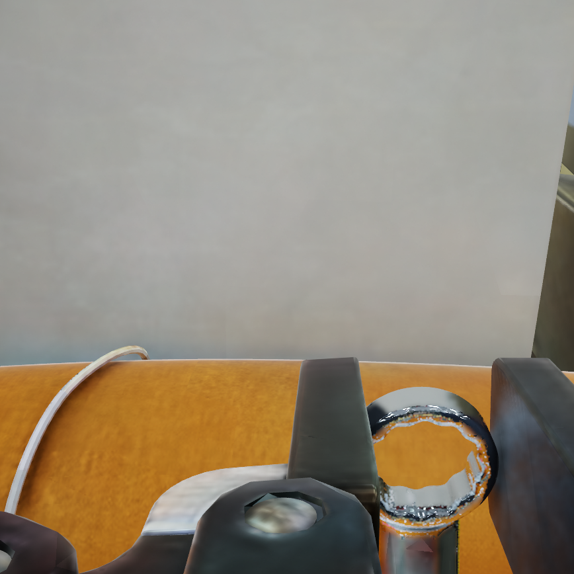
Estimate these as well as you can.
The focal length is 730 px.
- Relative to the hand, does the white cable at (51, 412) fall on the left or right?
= left
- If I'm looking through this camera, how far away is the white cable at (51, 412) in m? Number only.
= 0.382
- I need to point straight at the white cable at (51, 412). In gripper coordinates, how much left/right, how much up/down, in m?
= 0.161 left and 0.103 down
